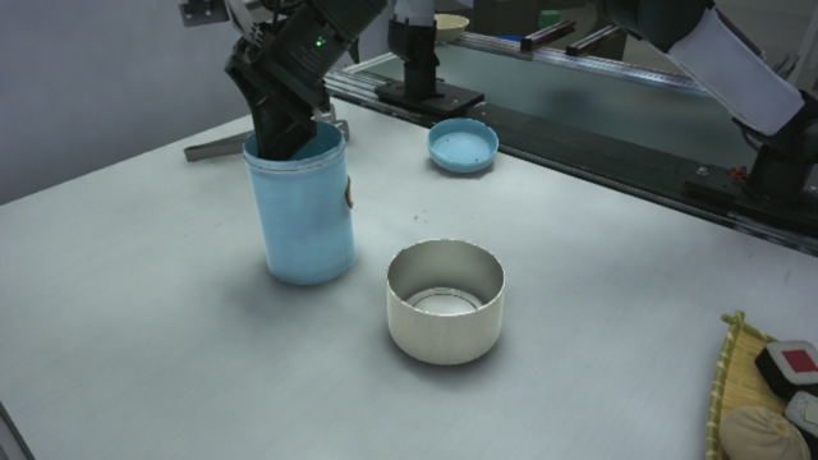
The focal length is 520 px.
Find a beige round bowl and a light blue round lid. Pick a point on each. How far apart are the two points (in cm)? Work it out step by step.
Beige round bowl: pixel (463, 276), depth ≈ 56.2 cm
Light blue round lid: pixel (442, 142), depth ≈ 84.5 cm
Offset in the image plane ≈ 19.3 cm
Depth offset = 84.5 - 56.2 = 28.3 cm
Distance = √(offset in the image plane² + depth offset²) = √(19.3² + 28.3²) = 34.3 cm
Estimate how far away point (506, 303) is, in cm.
56.2
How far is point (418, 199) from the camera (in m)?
0.74
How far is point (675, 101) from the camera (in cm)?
102.5
